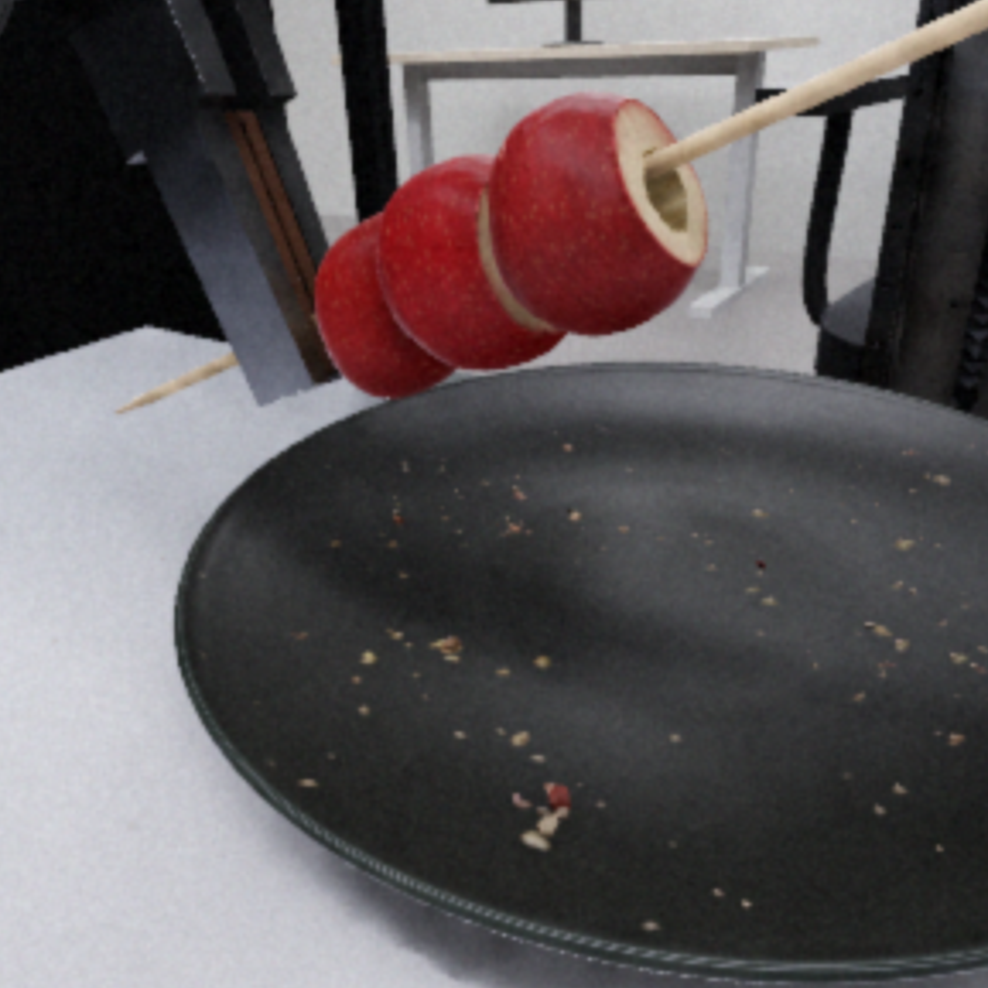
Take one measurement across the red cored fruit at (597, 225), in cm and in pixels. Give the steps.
Real span ≈ 2.9 cm
Endpoints: (537, 106), (645, 320)
Span in pixels = sqrt((645 - 537)^2 + (320 - 106)^2) = 240 px
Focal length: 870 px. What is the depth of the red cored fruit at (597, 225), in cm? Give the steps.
Depth = focal length * real span / span in pixels = 870 * 2.9 / 240 = 10.5 cm
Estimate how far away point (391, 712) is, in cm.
15.3
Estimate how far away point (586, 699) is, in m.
0.161
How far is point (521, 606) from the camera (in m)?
0.189
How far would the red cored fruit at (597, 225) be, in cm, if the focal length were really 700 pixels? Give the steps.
Depth = focal length * real span / span in pixels = 700 * 2.9 / 240 = 8.5 cm
